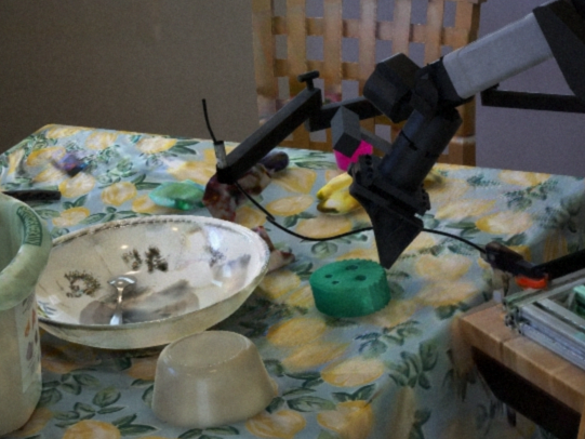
**How far is the spot at (309, 311) away from the green cylinder at pixel (362, 293) (meters)?**
0.08 meters.

**Camera-to-bowl at pixel (226, 376) range (meters)?**
3.13 meters.

**Camera distance of the green cylinder at pixel (362, 293) (meters)?**
3.35 meters.

**Between the spot at (410, 150) and the bowl at pixel (226, 376), how far is it (meters)?**
0.36 meters.

**So how far away from us is the spot at (395, 77) in this picture (meters)?**
3.26 meters.

**From this vantage point, how far off is the spot at (48, 180) (meters)?**
3.90 meters.

**Depth reading at the spot at (537, 54) (meters)?**
3.07 meters.

**Work out how far the spot at (410, 150) is from the camera's viewpoint. Give it in meters.**
3.25 meters.

